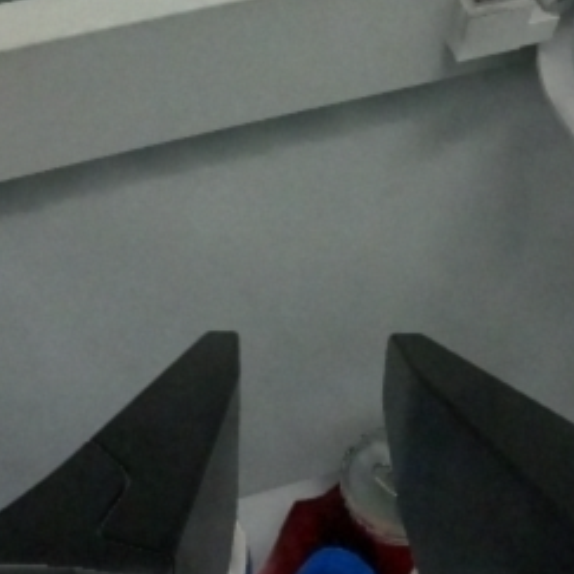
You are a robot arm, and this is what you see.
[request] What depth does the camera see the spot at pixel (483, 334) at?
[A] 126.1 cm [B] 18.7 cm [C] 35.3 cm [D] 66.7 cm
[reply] C
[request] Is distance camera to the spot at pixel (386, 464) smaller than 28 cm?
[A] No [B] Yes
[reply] A
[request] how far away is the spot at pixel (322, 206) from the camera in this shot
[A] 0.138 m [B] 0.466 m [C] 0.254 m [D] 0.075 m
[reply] C
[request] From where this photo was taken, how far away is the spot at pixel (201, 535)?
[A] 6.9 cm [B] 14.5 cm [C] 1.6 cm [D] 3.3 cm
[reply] A
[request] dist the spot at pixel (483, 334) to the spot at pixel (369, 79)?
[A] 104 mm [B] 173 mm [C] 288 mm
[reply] B
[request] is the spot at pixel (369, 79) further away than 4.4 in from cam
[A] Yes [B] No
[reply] A
